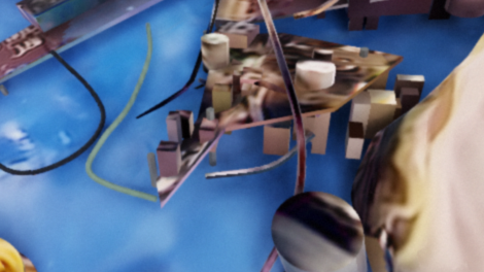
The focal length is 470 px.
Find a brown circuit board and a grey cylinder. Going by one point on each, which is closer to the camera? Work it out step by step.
Brown circuit board: pixel (229, 94), depth ≈ 16.8 cm
Grey cylinder: pixel (309, 219), depth ≈ 13.4 cm
Comparison: 13.4 < 16.8
Closer: grey cylinder
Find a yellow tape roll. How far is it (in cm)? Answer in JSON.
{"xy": [5, 268], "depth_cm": 16.0}
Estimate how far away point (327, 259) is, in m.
0.128
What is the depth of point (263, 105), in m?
0.162
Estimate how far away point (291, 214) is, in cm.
13.7
